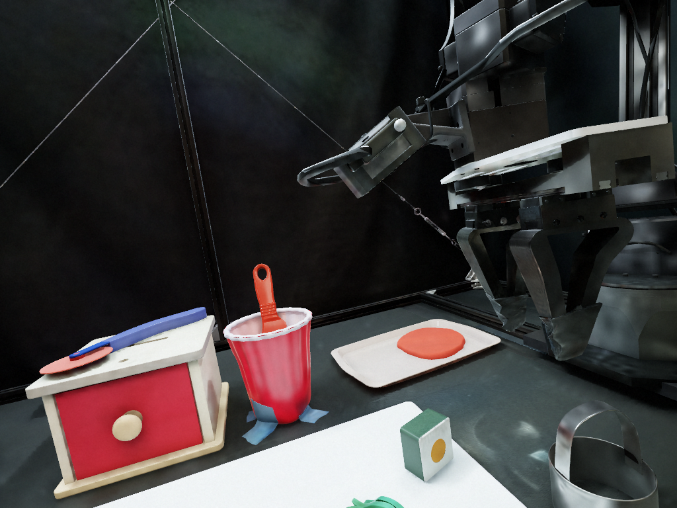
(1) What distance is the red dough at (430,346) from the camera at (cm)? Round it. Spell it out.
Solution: Forty-nine centimetres.
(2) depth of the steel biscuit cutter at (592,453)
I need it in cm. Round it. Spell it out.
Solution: Twenty-four centimetres.
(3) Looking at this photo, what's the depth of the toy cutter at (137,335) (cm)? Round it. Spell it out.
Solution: Thirty-nine centimetres.
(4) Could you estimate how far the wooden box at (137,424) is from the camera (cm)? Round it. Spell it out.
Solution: Thirty-one centimetres.
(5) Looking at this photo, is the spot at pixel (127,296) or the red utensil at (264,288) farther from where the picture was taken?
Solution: The spot at pixel (127,296).
